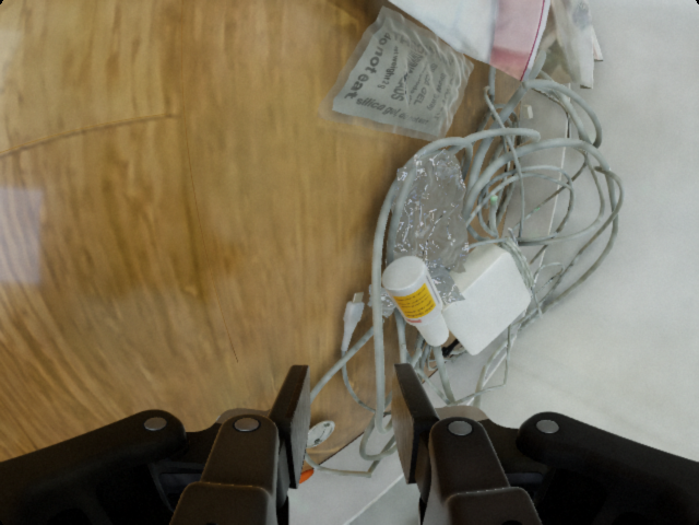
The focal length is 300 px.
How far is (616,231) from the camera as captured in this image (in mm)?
180

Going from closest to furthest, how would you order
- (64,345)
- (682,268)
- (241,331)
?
(64,345) < (241,331) < (682,268)

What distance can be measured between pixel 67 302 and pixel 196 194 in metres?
0.060

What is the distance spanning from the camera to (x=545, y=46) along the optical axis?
0.161m

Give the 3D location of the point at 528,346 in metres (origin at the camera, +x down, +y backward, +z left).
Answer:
(0.112, -0.341, -0.239)

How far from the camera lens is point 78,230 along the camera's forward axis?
0.214 feet

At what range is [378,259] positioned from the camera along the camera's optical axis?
14.6cm

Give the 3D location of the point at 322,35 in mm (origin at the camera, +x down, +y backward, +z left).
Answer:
(-93, -98, 11)

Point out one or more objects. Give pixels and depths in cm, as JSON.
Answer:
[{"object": "round whitish disc", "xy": [316, 436], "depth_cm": 18.7}, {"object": "crumpled clear wrapper", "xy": [443, 222], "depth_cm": 16.6}, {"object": "small dropper bottle", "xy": [421, 289], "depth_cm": 15.1}]

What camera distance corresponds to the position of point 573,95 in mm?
123

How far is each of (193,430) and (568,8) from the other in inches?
14.30

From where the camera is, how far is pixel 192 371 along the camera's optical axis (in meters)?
0.111

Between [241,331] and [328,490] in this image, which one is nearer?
[241,331]

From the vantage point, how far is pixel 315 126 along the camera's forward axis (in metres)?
0.114

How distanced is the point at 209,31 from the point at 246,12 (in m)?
0.016

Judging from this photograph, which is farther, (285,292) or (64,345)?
(285,292)

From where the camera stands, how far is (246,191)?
0.104 meters

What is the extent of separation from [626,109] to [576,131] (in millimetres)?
67
